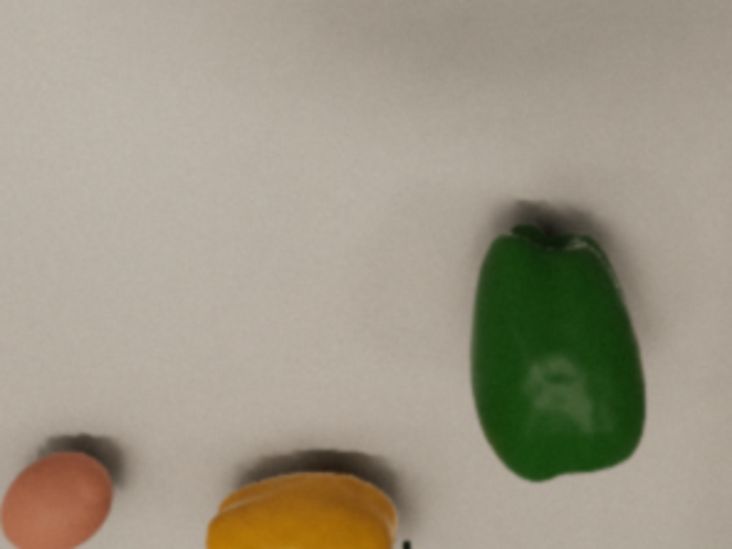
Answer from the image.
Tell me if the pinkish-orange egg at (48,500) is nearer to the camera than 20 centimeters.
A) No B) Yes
A)
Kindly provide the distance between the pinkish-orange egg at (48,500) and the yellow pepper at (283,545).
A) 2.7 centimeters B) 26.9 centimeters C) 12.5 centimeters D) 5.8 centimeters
C)
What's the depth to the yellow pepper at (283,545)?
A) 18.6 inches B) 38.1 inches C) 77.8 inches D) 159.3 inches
A)
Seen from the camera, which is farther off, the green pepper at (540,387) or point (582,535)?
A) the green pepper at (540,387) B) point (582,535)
B)
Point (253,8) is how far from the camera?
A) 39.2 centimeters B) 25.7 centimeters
A)
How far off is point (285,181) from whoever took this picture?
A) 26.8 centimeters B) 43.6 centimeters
B)
